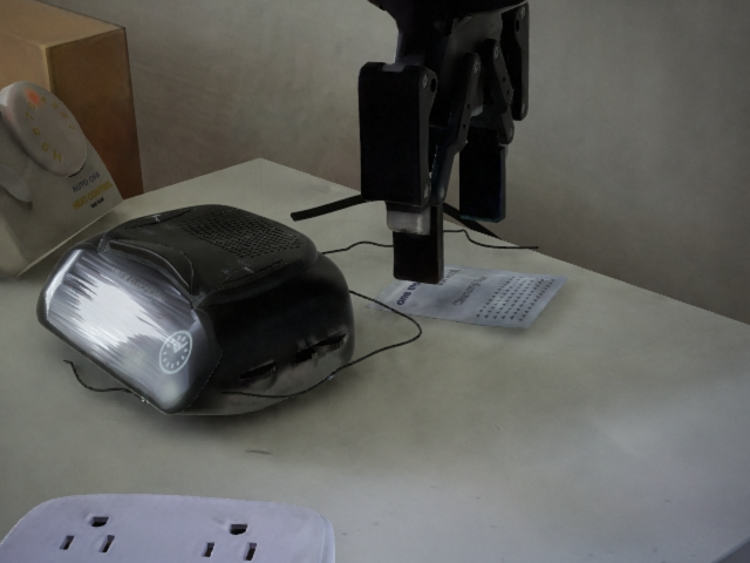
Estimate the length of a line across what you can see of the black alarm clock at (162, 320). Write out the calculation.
True span ≈ 12.7 cm
Edges: (63, 341), (346, 282)
Span in the image = sqrt((346 - 63)^2 + (341 - 282)^2) = 289 px
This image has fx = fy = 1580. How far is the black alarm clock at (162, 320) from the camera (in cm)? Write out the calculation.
Depth = focal length * true span / span in the image = 1580 * 12.7 / 289 = 69.4 cm
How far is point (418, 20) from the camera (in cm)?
66.4
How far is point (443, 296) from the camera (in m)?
0.749
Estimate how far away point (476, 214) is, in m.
0.771
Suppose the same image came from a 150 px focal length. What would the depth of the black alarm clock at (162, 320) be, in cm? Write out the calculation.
Depth = focal length * true span / span in the image = 150 * 12.7 / 289 = 6.6 cm
